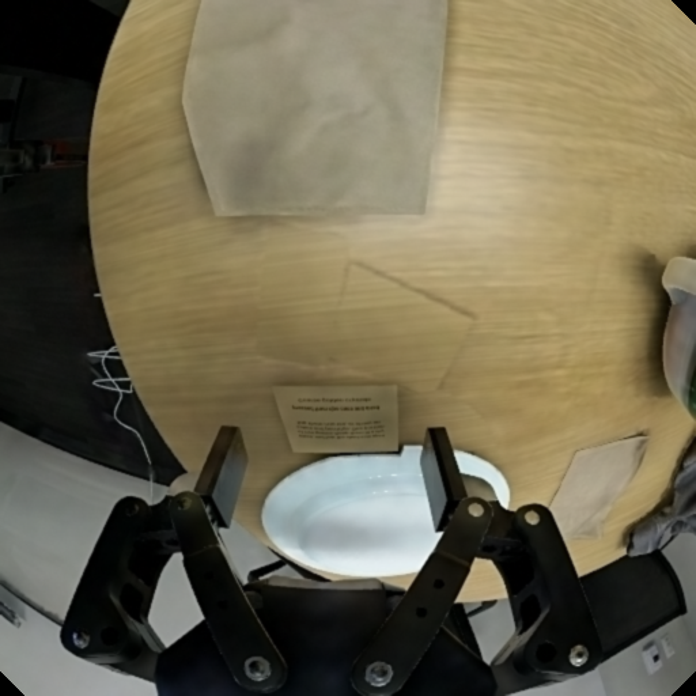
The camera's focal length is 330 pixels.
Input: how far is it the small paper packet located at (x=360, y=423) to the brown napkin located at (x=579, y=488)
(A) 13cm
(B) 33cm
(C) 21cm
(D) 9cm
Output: (C)
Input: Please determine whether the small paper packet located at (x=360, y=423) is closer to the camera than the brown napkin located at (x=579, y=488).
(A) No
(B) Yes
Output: (B)
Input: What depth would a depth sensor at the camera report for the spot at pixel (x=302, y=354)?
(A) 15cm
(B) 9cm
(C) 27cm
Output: (A)
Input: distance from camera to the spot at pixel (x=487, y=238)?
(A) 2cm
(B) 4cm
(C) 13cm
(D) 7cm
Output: (C)
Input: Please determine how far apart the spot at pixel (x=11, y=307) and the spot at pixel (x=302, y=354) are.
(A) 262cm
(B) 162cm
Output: (B)
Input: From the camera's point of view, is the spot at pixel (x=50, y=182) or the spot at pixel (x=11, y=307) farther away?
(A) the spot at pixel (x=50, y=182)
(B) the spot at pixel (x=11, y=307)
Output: (B)
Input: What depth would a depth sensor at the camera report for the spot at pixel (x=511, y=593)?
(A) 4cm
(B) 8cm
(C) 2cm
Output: (B)
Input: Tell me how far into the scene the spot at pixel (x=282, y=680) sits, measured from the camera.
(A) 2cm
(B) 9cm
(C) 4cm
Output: (C)
